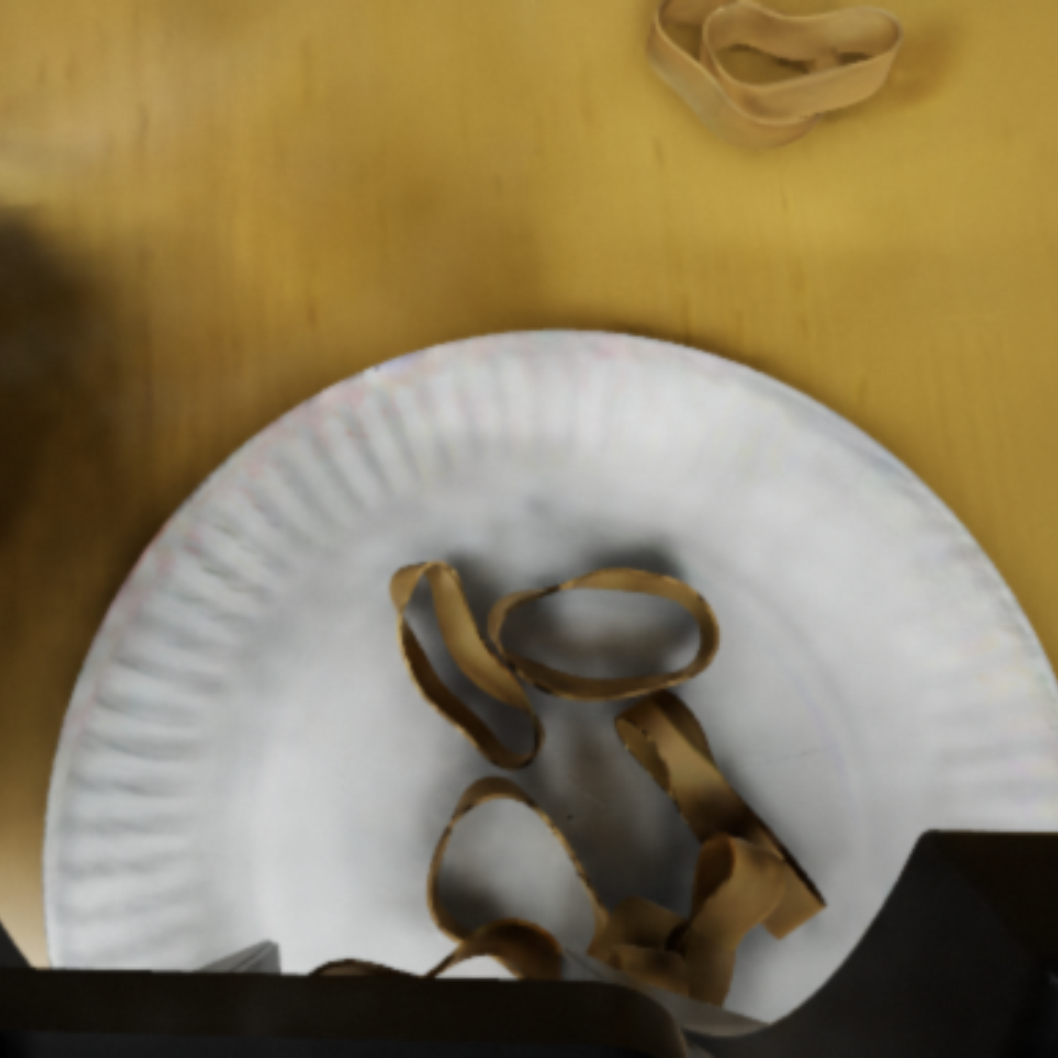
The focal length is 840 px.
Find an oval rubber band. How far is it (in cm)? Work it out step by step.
Location: (555, 681)
Opposite edges: (504, 661), (713, 608)
Span in the image = √((713 − 504)² + (661 − 608)²) = 216 px
True span ≈ 4.7 cm
Distance from the camera = focal length × true span / span in the image = 840 × 4.7 / 216 = 18.3 cm
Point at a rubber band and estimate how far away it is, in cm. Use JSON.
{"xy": [530, 949], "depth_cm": 14.8}
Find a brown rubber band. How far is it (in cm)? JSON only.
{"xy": [494, 792], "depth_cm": 18.1}
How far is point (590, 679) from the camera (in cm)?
19.4
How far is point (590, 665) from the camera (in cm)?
19.9
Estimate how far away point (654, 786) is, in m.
0.195
